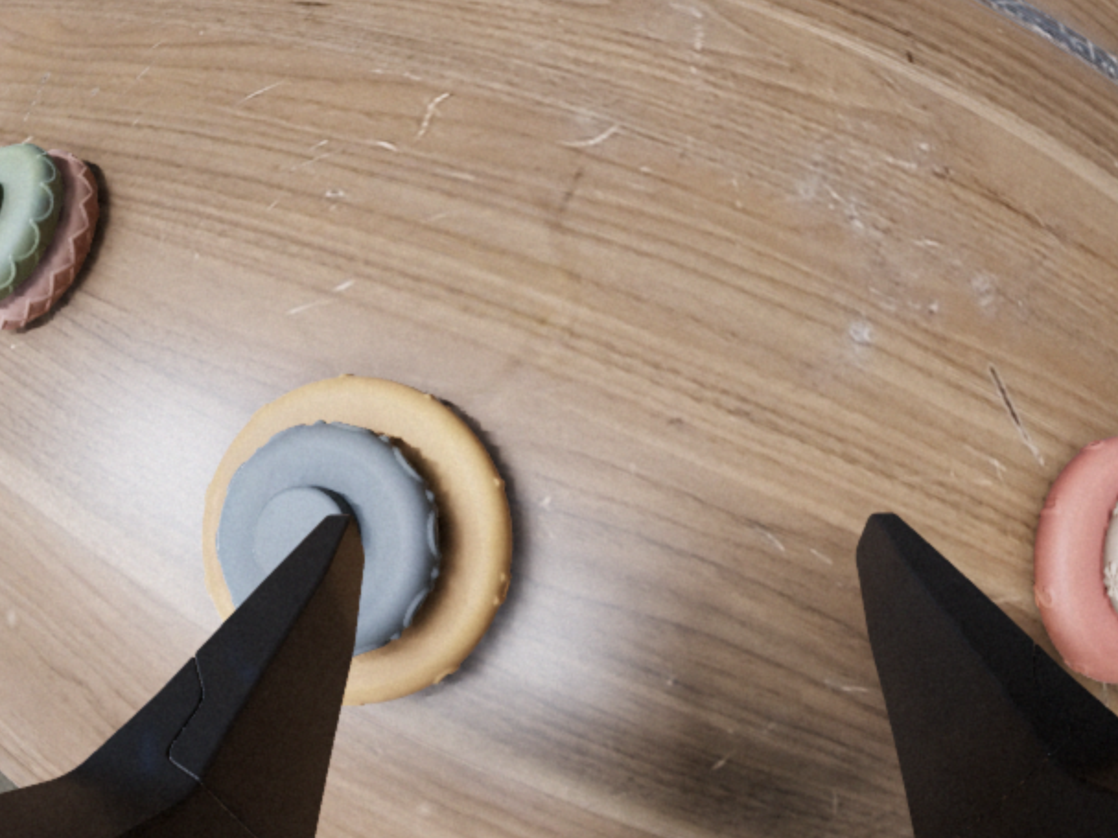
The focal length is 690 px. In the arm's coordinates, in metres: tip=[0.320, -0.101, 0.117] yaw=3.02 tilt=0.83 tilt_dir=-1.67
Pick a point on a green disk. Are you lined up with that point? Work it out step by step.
Green disk: pixel (8, 205)
Spot straight below the gripper: (600, 544)
Offset right in the picture ≈ -0.208 m
Offset up in the picture ≈ 0.114 m
Picture right, in the arm's axes = (cos(yaw), sin(yaw)) = (cos(3.02), sin(3.02)) = (-0.993, 0.121)
Picture up, in the arm's axes = (-sin(yaw), cos(yaw)) = (-0.121, -0.993)
Move = offset right * picture right + offset up * picture up = -0.208 * (-0.993, 0.121) + 0.114 * (-0.121, -0.993) = (0.193, -0.138) m
Target = tip + move = (0.320, -0.101) + (0.193, -0.138) = (0.513, -0.239) m
Distance to move = sqrt(0.193^2 + (-0.138)^2) = 0.237 m
Lined up (within 0.02 m)? 0.237 >= 0.02, so no
